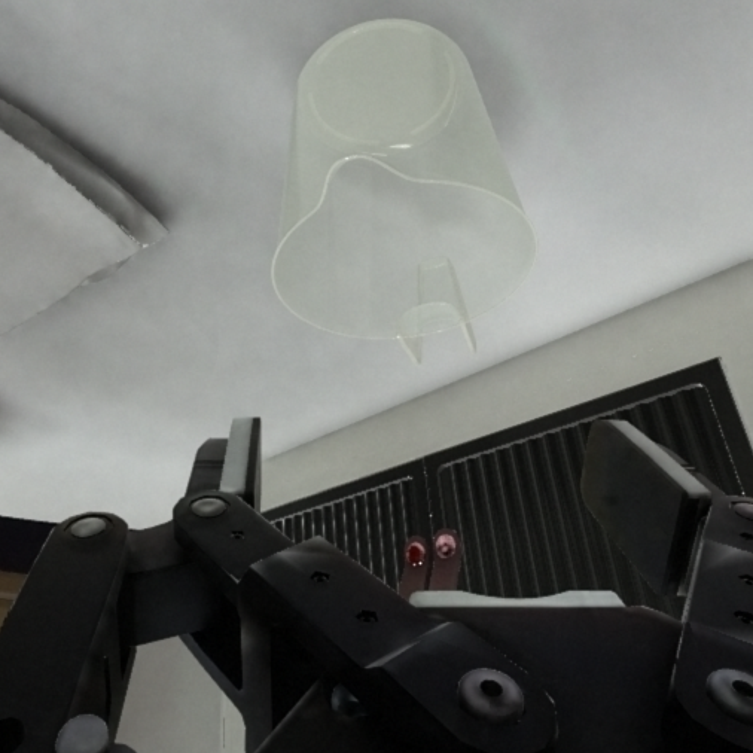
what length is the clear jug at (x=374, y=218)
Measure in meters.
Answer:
0.105
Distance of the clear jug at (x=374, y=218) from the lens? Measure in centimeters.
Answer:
26.7
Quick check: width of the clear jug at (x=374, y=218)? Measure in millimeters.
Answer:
72
